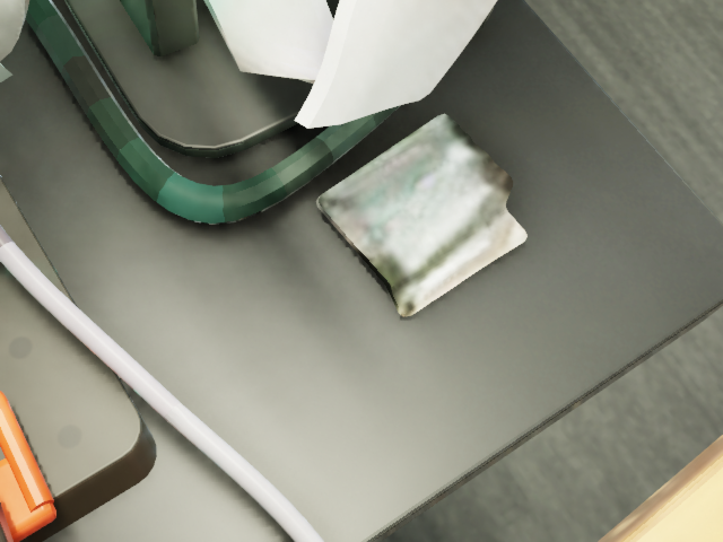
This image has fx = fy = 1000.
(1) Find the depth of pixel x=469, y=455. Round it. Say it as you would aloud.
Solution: Twenty-four centimetres
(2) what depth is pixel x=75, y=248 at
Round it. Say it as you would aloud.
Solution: Twenty-six centimetres
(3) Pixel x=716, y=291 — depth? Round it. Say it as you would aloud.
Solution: Twenty-six centimetres
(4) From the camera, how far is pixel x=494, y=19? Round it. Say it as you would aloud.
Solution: Twenty-nine centimetres
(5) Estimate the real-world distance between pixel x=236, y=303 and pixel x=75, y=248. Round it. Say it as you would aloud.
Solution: Four centimetres
